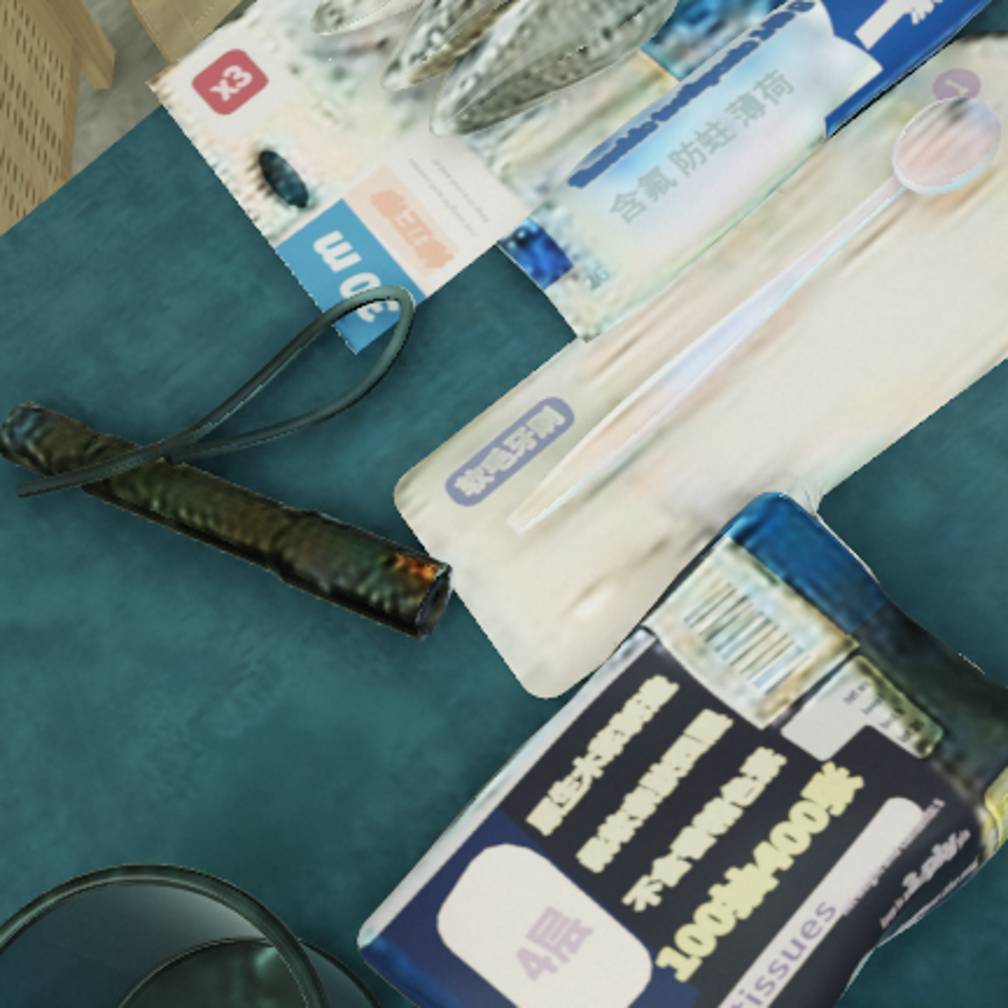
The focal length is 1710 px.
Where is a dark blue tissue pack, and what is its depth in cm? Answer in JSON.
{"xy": [766, 869], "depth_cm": 38.9}
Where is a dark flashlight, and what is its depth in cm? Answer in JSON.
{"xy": [271, 537], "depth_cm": 46.9}
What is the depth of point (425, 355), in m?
0.504
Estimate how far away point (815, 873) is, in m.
0.387
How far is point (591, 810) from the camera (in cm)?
40.5
